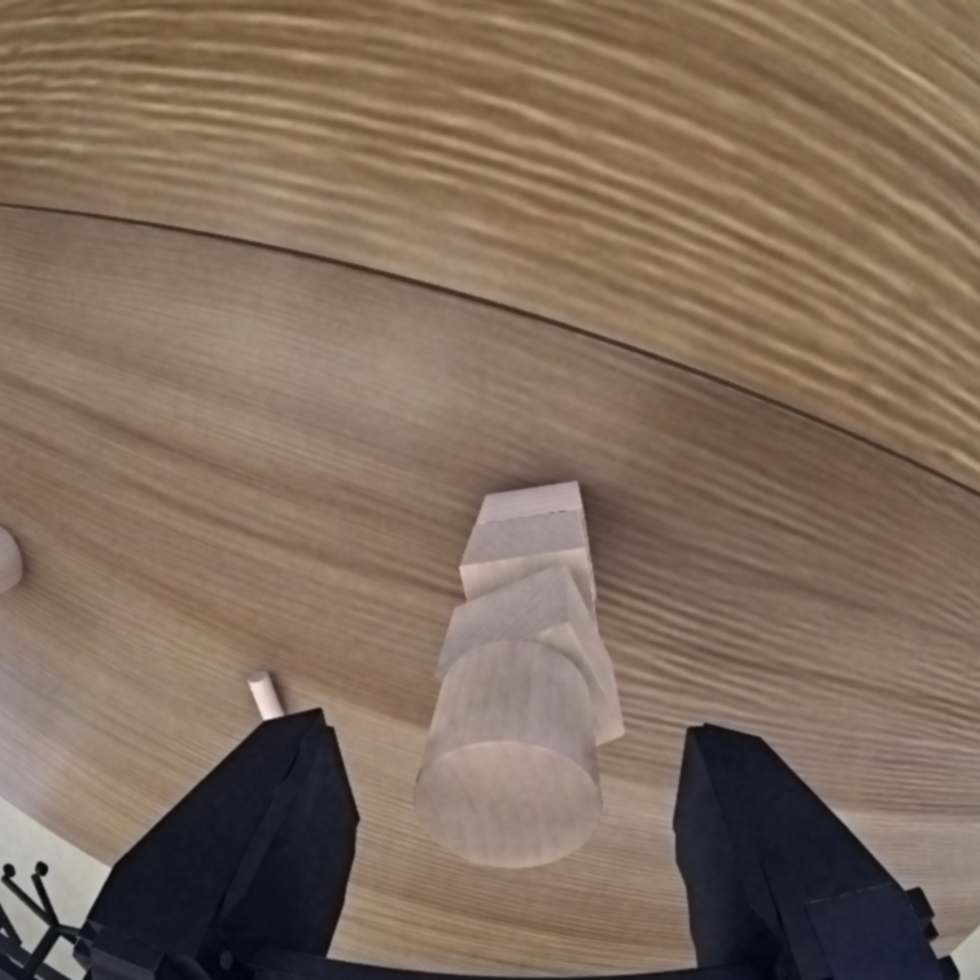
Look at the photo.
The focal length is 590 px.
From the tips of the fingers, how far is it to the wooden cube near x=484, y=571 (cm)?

5.7 cm.

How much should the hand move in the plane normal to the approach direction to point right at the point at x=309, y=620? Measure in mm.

Left by 83 mm, down by 34 mm.

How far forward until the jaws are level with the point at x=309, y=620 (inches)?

4.5 in.

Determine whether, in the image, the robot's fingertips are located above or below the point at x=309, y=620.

Below.

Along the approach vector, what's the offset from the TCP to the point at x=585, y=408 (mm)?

115 mm.

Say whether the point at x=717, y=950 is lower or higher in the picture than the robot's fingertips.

Lower.

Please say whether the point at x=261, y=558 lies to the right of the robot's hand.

Nope.

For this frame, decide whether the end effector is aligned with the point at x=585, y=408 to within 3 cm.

Nope.

